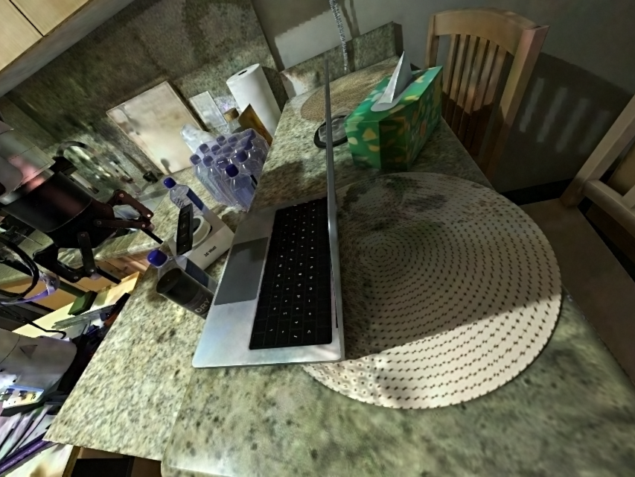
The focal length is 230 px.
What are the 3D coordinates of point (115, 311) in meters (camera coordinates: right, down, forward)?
(-0.744, 0.269, 0.815)

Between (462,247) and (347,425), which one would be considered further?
(462,247)

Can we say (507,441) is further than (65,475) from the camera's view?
No

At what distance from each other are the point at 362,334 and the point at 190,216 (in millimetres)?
589

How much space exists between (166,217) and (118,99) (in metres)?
0.62

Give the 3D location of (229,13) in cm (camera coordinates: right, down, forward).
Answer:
(-31.5, -79.1, 80.9)

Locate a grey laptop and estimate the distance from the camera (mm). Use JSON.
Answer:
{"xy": [271, 260], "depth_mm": 398}

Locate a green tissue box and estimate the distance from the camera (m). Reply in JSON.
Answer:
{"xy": [411, 100], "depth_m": 0.411}

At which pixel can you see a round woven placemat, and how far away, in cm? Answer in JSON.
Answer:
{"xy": [432, 294], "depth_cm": 28.9}

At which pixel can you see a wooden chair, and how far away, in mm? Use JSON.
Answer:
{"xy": [504, 30], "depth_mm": 538}

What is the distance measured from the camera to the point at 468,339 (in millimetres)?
249

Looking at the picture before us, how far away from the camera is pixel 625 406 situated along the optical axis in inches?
7.60

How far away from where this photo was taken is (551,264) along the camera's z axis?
0.884 feet

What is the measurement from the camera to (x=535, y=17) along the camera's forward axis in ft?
2.74

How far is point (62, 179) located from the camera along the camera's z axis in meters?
0.29

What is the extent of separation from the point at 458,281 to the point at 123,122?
1.49 metres

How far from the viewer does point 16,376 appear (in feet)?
1.93

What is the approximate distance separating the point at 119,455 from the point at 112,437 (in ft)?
4.41

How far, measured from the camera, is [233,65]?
0.92m

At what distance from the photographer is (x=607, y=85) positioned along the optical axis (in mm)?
982

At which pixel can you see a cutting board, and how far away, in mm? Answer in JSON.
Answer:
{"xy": [140, 119], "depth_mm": 1068}

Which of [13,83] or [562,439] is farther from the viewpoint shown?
[13,83]
